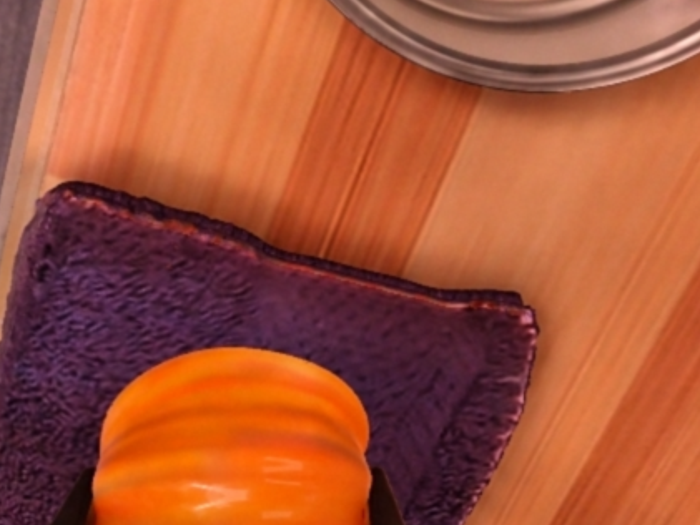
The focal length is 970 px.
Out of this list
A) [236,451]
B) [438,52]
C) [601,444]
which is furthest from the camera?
[601,444]

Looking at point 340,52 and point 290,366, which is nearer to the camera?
point 290,366

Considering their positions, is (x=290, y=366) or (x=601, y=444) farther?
(x=601, y=444)

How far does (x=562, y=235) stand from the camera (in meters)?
0.210

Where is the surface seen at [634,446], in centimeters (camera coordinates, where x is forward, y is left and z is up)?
(23.6, -6.8, -4.4)

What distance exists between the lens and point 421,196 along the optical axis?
0.670 feet

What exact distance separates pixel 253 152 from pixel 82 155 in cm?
3.5

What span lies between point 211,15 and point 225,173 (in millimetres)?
33

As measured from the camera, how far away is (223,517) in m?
0.133

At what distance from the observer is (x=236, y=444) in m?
0.135

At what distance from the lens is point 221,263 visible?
19.6 centimetres

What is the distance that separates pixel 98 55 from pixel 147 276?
4.5 centimetres

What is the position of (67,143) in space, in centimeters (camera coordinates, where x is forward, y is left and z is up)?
(19.6, 5.8, 2.4)

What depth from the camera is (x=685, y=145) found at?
201 mm

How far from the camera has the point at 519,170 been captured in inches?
7.97

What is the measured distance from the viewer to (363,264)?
21.1 centimetres

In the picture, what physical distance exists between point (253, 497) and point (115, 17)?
99 millimetres

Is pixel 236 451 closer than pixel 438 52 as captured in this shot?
Yes

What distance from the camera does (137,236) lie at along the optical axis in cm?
19.2

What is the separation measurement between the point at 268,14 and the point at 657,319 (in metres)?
0.109

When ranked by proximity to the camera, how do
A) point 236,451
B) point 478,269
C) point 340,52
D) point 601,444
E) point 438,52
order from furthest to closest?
point 601,444 > point 478,269 > point 340,52 > point 438,52 > point 236,451

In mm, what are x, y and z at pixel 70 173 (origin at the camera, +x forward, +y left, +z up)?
(199, 58, 18)
